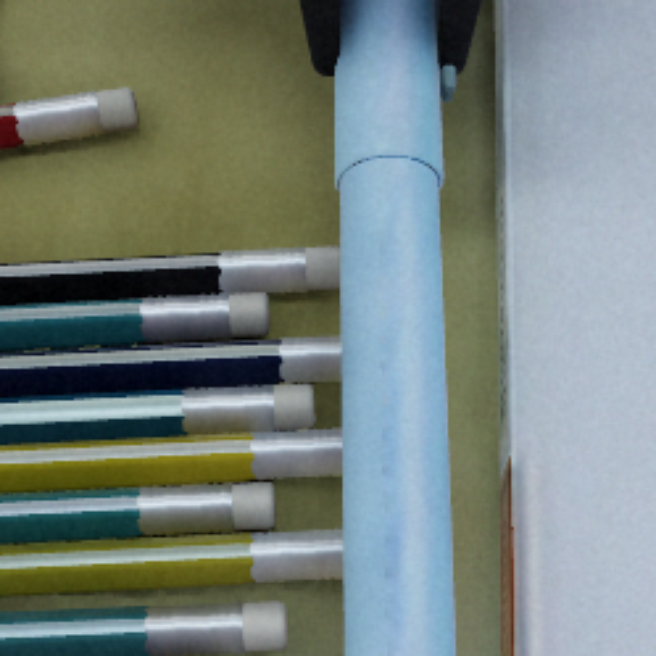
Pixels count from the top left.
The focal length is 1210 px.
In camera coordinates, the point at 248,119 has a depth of 20.6 centimeters.
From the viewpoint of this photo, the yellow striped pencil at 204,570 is 16.7 centimeters away.
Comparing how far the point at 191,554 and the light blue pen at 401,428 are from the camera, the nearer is the light blue pen at 401,428.
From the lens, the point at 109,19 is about 21.6 centimeters away.
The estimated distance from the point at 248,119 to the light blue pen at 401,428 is 8.9 centimeters.
